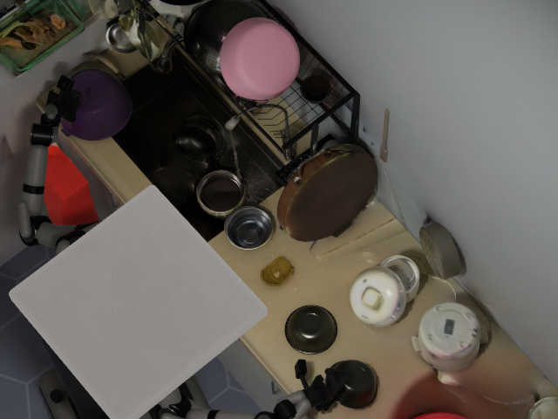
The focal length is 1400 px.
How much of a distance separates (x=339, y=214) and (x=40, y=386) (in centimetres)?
127.7

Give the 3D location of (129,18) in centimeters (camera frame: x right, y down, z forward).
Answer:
(-45.3, -57.7, 423.7)

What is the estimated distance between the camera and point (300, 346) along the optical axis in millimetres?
4025

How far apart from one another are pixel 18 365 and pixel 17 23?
4.214ft

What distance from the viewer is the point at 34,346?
4.934 metres

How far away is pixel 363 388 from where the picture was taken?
3902mm

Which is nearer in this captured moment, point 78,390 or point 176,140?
point 78,390

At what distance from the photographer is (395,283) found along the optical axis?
3990 mm

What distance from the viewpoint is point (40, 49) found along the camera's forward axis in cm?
425.7

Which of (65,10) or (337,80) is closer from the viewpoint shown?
(337,80)

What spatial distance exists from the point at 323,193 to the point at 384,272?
285 mm

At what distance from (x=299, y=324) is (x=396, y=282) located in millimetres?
303

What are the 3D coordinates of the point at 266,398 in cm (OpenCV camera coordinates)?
(-4.1, 60.7, 449.7)

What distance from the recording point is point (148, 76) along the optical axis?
4.557m

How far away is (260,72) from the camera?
12.455 ft

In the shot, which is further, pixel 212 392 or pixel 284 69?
pixel 212 392

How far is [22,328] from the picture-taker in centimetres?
496.6
